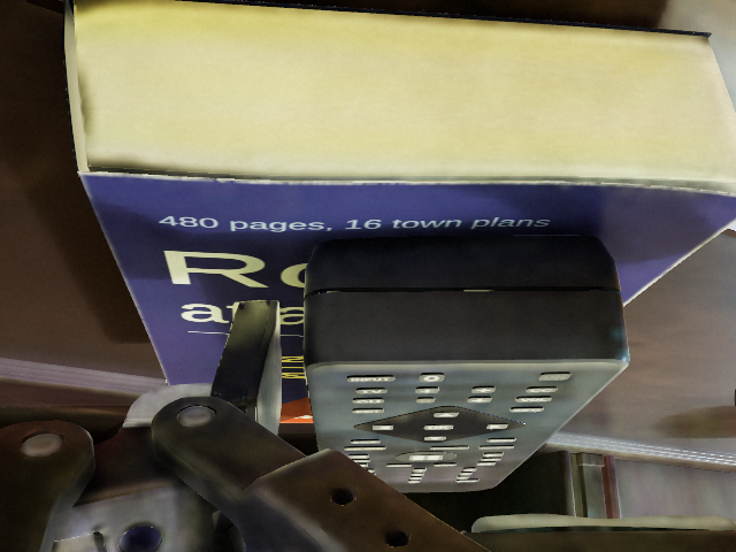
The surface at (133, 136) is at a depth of 5.2 in.
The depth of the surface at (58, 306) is 11.0 in.
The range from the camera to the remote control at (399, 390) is 6.3 in.
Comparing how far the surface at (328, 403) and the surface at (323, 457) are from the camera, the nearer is the surface at (323, 457).
